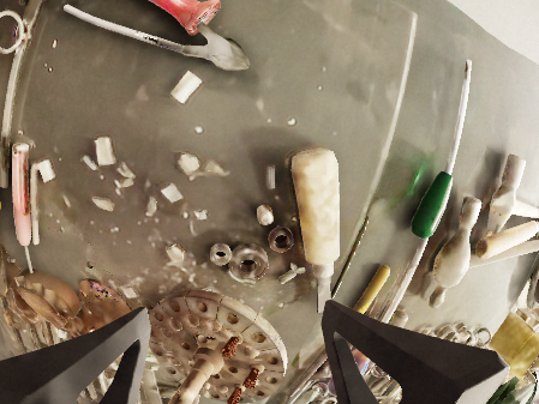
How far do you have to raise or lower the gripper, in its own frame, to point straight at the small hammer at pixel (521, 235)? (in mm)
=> 14 down
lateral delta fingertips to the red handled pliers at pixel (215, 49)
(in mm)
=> 12 left
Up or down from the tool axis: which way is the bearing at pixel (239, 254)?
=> down
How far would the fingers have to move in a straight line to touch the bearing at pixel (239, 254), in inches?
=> 3.9
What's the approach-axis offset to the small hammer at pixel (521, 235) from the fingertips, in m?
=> 0.073
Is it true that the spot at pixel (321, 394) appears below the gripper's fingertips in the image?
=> yes
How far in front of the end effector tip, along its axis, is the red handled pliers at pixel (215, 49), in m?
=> 0.082
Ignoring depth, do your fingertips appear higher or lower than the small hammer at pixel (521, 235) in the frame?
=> lower
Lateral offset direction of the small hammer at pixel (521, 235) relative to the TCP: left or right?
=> right
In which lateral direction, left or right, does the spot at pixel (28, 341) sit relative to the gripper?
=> left
